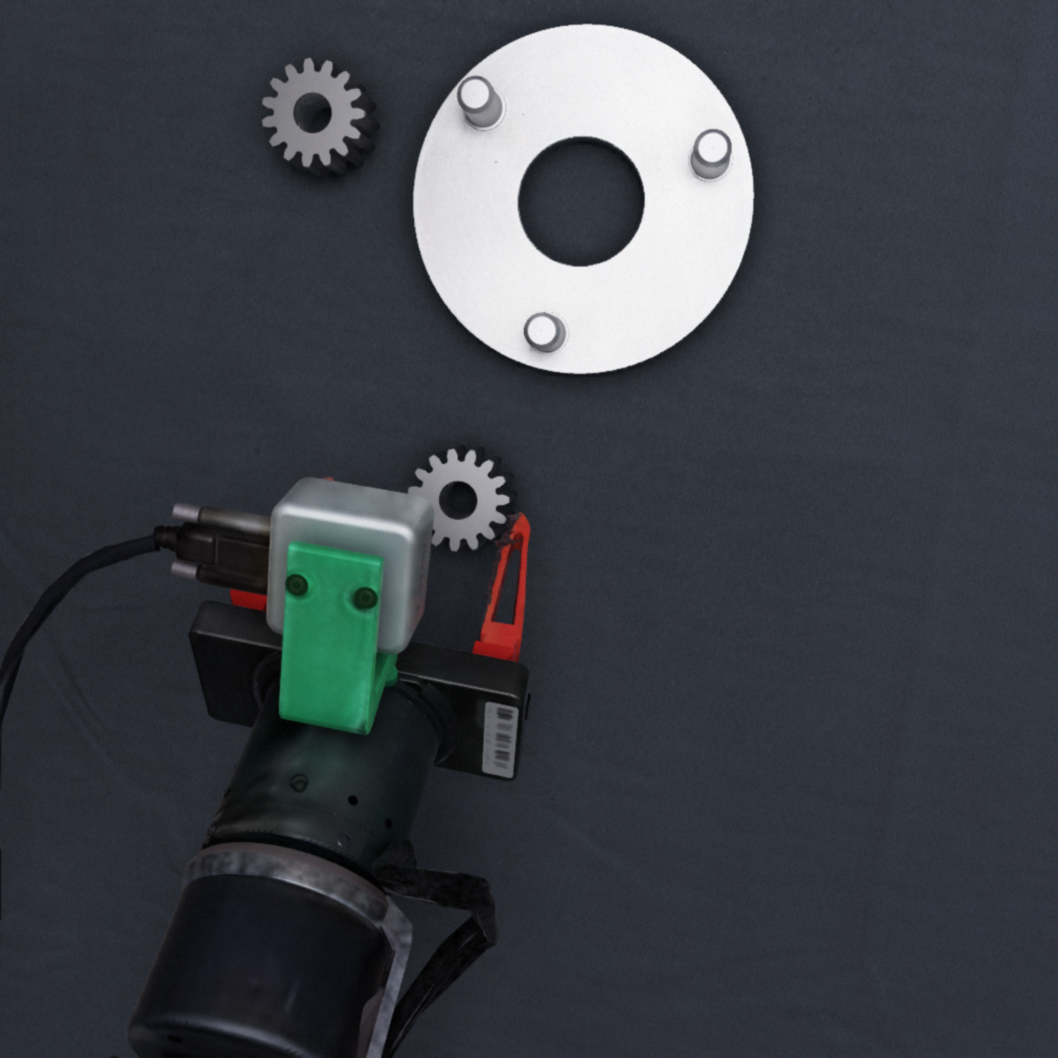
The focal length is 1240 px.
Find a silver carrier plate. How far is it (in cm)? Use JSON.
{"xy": [530, 117], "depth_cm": 49.8}
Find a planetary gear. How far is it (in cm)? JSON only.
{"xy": [481, 476], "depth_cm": 49.9}
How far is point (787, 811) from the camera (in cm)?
52.7
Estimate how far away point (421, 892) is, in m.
0.325
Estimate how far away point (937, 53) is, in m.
0.485
